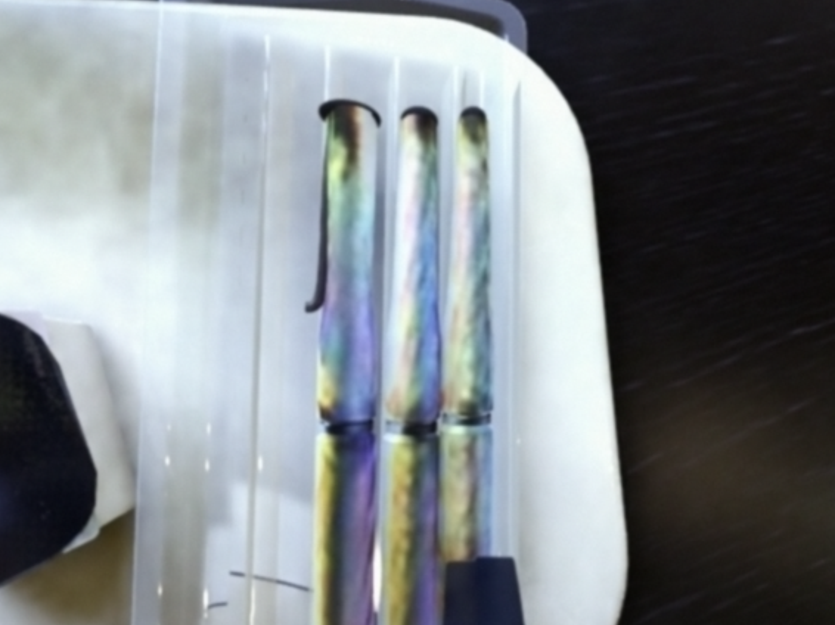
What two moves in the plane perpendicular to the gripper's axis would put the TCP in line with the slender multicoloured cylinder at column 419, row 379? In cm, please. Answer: Left 1.1 cm; up 3.9 cm.
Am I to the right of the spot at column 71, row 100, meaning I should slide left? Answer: Yep.
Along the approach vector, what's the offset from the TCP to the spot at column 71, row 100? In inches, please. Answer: 1.0 in.
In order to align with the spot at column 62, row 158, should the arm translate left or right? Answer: Left.
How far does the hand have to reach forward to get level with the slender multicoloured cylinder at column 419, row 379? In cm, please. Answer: 1.1 cm.
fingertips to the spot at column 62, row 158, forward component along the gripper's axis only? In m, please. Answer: 0.023 m.
